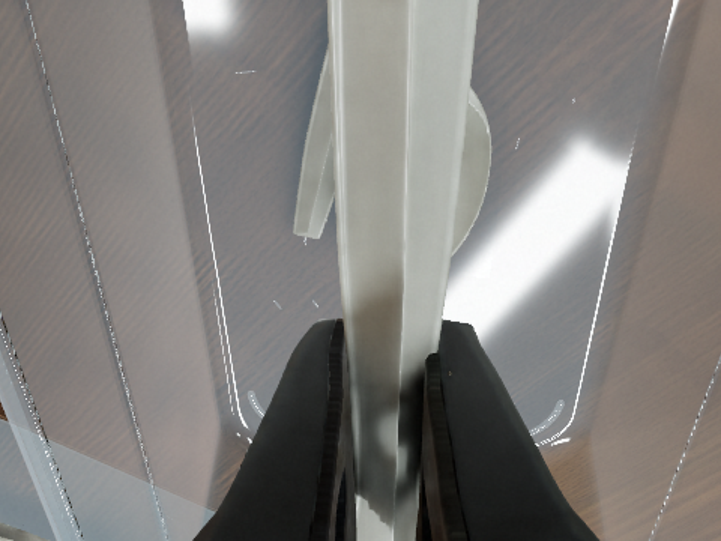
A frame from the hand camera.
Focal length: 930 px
Query: From the camera, how far is pixel column 377, row 8?
Result: 6 cm
Query: At what distance from the camera does pixel column 407, row 187 appear?
Result: 7 cm
Query: how far pixel column 407, row 187 from pixel column 418, row 409
Result: 3 cm
Query: Calculate the distance from pixel column 451, row 163 to pixel column 437, row 365.
Result: 2 cm
Query: In this picture, how far from the camera is pixel column 365, row 265?
Result: 8 cm
